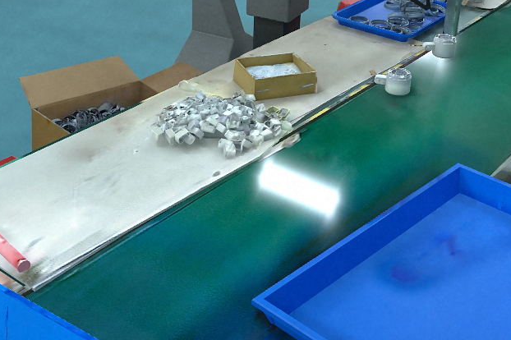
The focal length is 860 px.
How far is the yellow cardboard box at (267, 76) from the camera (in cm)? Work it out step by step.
Actual size ≈ 19.9 cm
Edges: (234, 81), (317, 71)
Apparent size = √((317 - 234)² + (81 - 71)²) = 84 px
Distance from the camera = focal length · actual size / apparent size = 860 · 19.9 / 84 = 203.7 cm
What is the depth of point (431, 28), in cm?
241.2
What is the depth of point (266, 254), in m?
1.434
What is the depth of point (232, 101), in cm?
190.8
